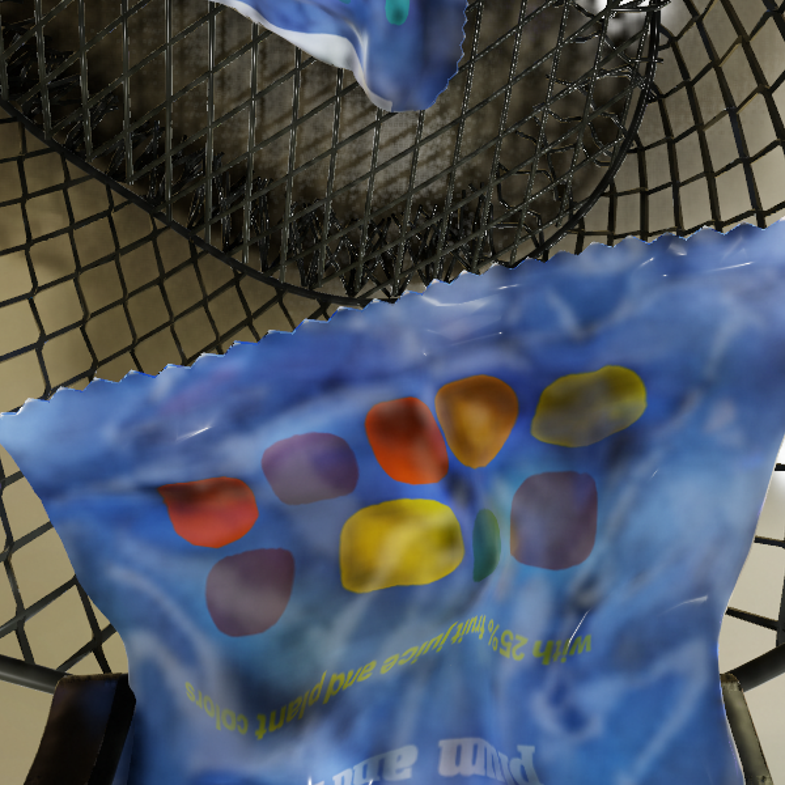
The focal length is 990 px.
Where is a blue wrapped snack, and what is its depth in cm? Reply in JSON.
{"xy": [476, 611], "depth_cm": 7.9}
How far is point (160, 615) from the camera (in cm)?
8.2
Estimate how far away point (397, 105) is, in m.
0.159
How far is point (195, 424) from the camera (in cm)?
8.6
